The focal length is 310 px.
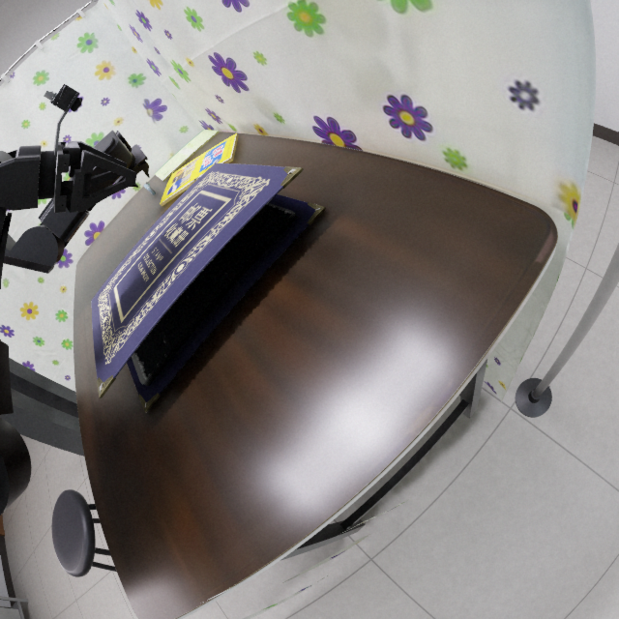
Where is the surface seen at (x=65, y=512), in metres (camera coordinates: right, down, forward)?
(-0.827, 0.687, 0.679)

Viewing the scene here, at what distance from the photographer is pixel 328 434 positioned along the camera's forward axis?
0.750ft

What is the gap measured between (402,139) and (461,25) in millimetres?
179

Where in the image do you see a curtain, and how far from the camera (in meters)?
(593, 93), 0.113 meters

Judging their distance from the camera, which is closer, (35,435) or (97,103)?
(35,435)

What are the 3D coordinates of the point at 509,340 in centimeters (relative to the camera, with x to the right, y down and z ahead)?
(36.5, 5.7, 49.5)

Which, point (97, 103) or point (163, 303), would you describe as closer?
point (163, 303)

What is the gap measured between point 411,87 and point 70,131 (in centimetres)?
92.3

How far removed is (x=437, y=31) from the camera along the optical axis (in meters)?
0.163

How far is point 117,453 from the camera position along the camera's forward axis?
31.7 cm

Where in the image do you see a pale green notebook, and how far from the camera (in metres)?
[185,152], 0.804 metres

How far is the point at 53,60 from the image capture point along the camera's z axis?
1.533 feet

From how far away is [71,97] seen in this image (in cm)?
21.0

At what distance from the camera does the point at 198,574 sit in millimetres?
200

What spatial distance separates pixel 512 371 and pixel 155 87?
1.239 meters

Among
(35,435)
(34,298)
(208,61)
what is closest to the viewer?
(208,61)

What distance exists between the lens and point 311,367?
266 millimetres

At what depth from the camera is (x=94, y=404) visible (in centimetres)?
38.9

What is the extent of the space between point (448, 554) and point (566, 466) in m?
0.409
